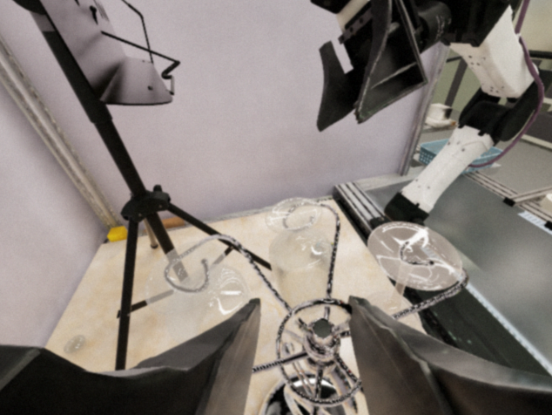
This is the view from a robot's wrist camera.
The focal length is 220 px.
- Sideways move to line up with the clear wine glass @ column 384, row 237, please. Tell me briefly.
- 6.8 cm right or so.
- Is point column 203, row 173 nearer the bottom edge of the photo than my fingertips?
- No.
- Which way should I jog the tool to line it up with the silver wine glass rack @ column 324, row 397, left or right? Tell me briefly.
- That's right.
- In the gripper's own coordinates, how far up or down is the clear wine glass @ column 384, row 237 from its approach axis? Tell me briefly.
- You'd move 2.7 cm down.
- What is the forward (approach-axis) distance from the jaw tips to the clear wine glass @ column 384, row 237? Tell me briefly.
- 7.4 cm ahead.
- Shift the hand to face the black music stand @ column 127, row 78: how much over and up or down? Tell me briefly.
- 16.1 cm left and 9.7 cm up, roughly.
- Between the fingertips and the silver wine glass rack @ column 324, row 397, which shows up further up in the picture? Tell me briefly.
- In the picture, the fingertips appear further up.
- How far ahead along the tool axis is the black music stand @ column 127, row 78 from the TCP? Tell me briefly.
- Approximately 14.4 cm.
